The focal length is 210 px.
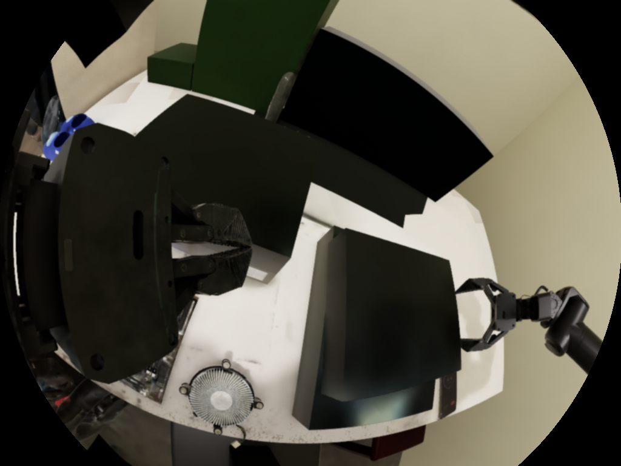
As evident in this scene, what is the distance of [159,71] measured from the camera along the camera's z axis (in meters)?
0.426

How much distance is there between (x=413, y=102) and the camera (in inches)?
17.71

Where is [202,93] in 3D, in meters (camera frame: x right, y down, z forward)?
(-0.333, -0.430, 0.509)

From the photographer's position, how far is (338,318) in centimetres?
25.8

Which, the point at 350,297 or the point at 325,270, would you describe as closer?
the point at 350,297

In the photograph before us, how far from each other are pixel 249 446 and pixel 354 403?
62.1cm

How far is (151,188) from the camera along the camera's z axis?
62mm

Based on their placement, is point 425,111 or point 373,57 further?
point 425,111

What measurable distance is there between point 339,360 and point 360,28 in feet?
4.404

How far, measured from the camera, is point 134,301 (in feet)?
0.165

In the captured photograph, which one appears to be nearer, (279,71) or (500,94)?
(279,71)

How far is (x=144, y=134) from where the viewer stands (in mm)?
237

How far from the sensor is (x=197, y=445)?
1.330 ft

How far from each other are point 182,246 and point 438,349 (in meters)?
0.445

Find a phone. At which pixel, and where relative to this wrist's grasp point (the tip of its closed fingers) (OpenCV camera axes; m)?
(449, 401), offset (0.433, 0.433, 0.157)

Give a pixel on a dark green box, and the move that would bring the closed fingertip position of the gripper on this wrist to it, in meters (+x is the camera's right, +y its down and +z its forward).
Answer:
(167, 71), offset (-0.384, -0.518, 0.229)

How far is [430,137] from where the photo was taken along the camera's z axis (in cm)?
52.2

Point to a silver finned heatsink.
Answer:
[225, 407]

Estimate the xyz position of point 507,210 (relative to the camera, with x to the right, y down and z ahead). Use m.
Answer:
(1.262, -0.146, 0.964)

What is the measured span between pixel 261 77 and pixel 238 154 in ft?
1.152
